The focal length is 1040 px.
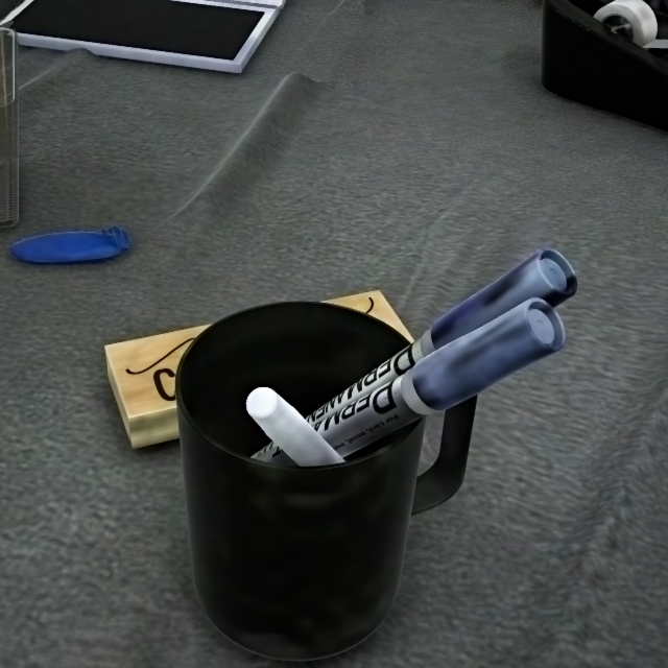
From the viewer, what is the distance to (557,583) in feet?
1.339

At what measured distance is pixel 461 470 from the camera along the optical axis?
1.295 feet

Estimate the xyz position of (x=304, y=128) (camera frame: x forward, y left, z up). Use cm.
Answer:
(68.9, 2.0, 13.5)

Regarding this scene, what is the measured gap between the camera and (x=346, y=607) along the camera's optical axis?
354 mm

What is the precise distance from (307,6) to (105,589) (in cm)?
58.8

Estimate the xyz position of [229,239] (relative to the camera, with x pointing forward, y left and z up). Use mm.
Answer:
(586, 59, 53)

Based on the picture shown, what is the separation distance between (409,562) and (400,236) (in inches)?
9.17

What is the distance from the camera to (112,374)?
1.516ft

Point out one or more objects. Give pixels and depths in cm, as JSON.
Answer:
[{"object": "white marker", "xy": [279, 411], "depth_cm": 26.9}, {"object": "tape roll", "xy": [642, 21], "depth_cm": 69.2}]

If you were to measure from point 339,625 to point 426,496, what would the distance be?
2.63 inches

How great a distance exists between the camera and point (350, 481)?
0.312 metres

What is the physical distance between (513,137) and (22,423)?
1.262 ft

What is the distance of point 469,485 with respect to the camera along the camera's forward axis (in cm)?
44.7

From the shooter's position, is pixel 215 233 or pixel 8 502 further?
pixel 215 233

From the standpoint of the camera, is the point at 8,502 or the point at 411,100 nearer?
the point at 8,502

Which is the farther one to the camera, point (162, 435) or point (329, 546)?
point (162, 435)

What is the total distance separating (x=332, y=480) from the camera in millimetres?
309

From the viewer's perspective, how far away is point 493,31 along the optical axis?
2.728 ft
